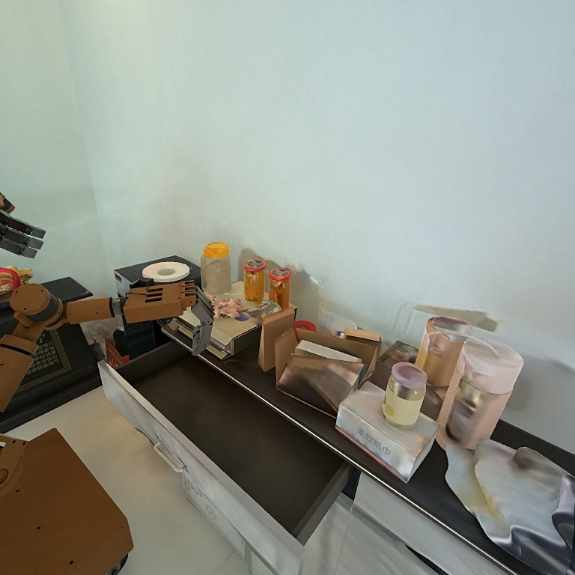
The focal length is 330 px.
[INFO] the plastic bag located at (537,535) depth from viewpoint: 52.4 cm
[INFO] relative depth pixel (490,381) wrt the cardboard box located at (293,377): -20.0 cm
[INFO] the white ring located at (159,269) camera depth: 133.5 cm
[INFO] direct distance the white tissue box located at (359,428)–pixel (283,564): 27.7 cm
